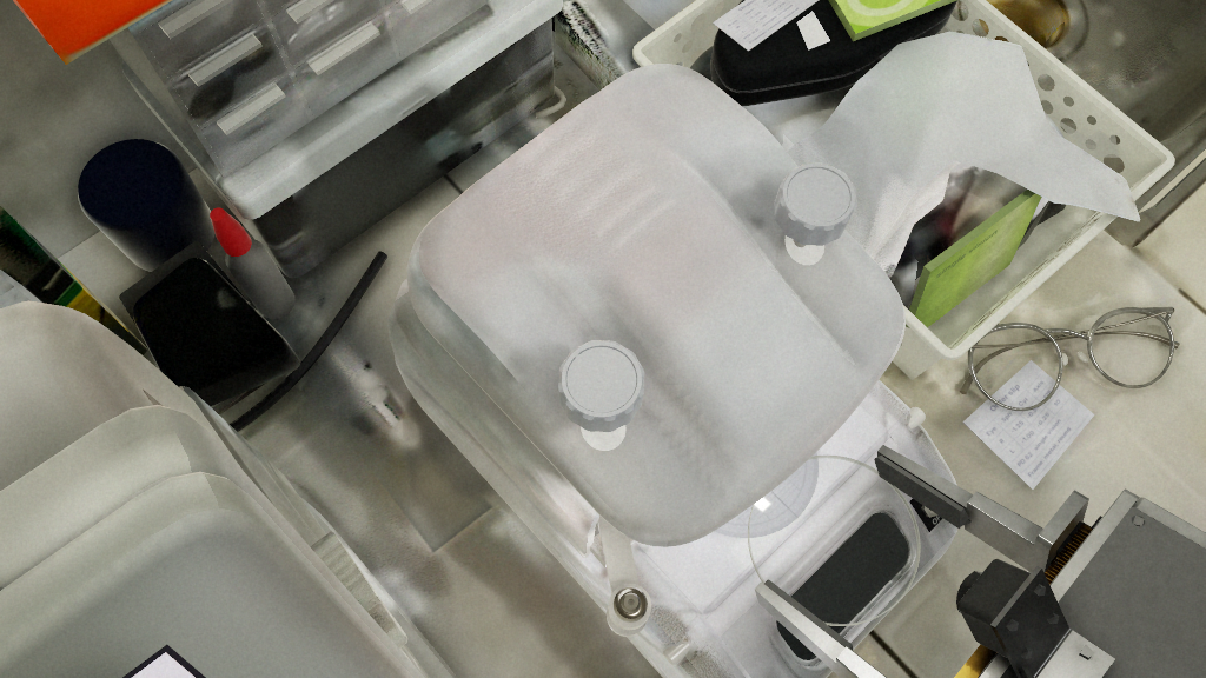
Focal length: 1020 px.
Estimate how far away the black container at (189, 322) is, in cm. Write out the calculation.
True span: about 7.7 cm
Endpoints: (153, 286), (254, 387)
Span in pixels = sqrt((254 - 153)^2 + (387 - 286)^2) = 143 px
Depth = focal length * true span / span in pixels = 1020 * 7.7 / 143 = 54.9 cm
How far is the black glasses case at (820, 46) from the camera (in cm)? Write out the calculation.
True span: about 15.1 cm
Endpoints: (710, 69), (946, 21)
Span in pixels = sqrt((946 - 710)^2 + (69 - 21)^2) = 241 px
Depth = focal length * true span / span in pixels = 1020 * 15.1 / 241 = 63.9 cm
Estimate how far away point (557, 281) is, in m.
0.38
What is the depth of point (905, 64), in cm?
60.1
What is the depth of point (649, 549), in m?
0.46
